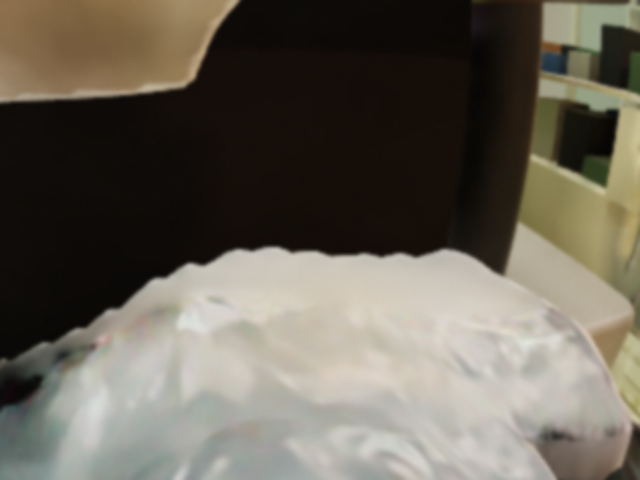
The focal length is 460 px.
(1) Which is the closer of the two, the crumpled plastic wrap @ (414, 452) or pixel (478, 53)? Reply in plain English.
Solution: It's the crumpled plastic wrap @ (414, 452).
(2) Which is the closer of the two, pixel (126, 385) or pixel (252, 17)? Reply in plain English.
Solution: It's pixel (126, 385).
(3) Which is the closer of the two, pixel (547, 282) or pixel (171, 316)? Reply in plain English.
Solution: It's pixel (171, 316).
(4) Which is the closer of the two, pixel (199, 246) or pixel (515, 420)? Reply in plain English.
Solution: It's pixel (515, 420).
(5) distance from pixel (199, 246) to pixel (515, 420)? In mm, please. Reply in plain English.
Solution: Around 214 mm, point to point.
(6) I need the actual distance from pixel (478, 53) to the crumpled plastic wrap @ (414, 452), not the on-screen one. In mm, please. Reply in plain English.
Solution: About 685 mm.
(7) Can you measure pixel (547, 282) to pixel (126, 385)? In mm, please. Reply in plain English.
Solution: Estimated: 852 mm.
